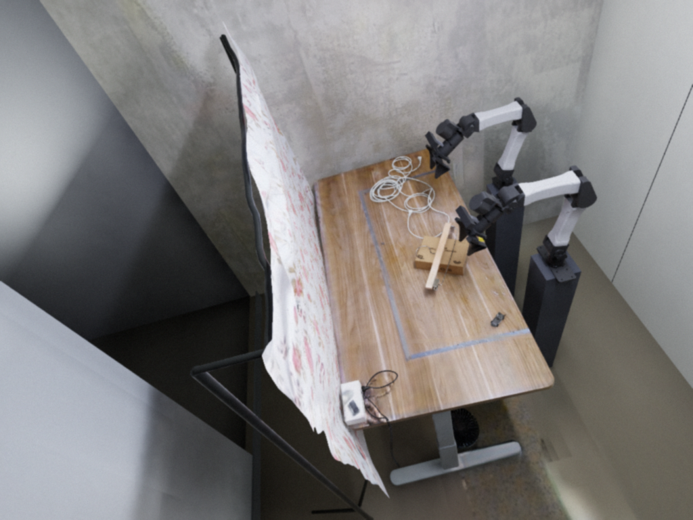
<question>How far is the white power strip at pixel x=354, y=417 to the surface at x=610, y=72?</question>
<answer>6.6 feet</answer>
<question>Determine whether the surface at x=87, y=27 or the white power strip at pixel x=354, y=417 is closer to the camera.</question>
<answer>the white power strip at pixel x=354, y=417</answer>
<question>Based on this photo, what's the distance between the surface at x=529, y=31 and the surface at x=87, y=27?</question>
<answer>6.5 feet</answer>
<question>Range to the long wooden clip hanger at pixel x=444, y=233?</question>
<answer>5.9 feet</answer>
